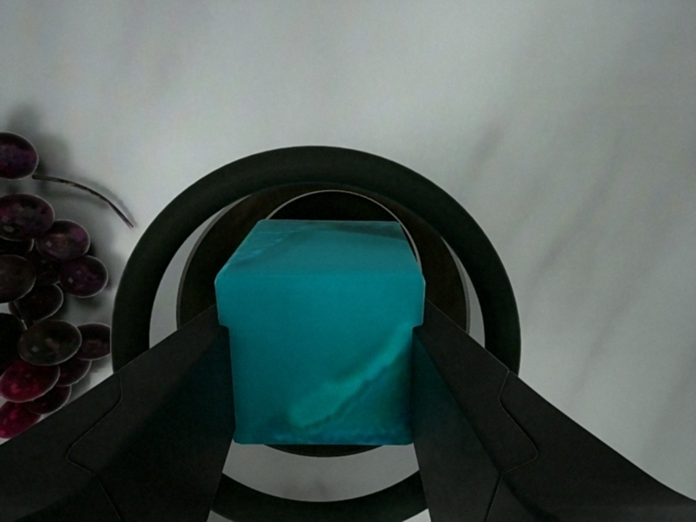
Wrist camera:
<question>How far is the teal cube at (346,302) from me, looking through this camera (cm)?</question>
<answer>6.7 centimetres</answer>
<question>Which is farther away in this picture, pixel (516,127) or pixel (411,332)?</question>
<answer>pixel (516,127)</answer>
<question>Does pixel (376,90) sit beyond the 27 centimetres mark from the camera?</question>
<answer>no</answer>
